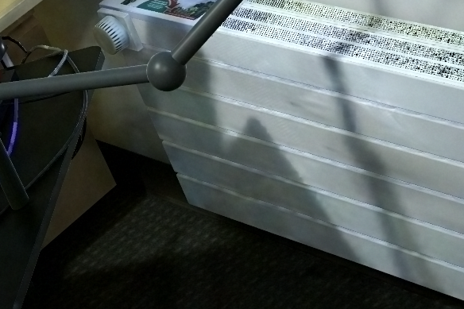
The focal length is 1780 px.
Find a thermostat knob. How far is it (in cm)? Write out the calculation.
Location: (107, 39)
Opposite edges: (100, 21), (121, 49)
Span in pixels = sqrt((121 - 100)**2 + (49 - 21)**2) = 35 px
Actual span ~ 6.2 cm
Distance from the camera = focal length * actual span / span in pixels = 1780 * 6.2 / 35 = 315.3 cm
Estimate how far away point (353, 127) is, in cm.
272.4
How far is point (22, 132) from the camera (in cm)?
251.1
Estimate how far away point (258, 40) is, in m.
2.78
